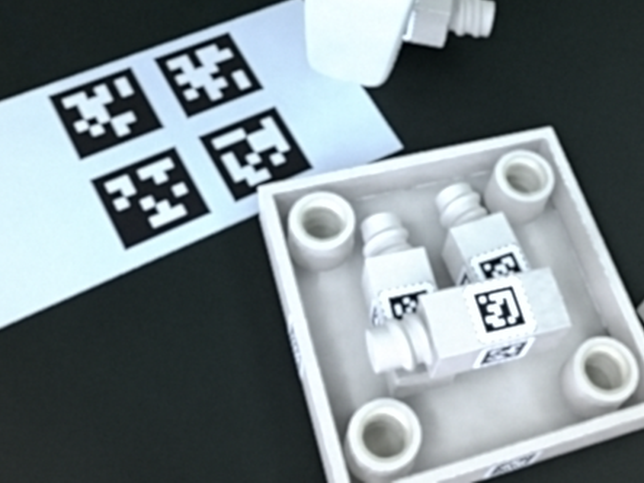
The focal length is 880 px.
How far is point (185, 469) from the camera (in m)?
0.397
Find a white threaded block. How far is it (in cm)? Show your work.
Position in the image: (448, 329)
Edge pixels: (367, 351), (563, 302)
Apparent span = √((563 − 367)² + (351 − 302)²) = 202 px
Actual span ≈ 9.0 cm
Depth = focal length × actual span / apparent span = 880 × 9.0 / 202 = 39.2 cm
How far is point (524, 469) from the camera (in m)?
0.420
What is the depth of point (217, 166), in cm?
47.5
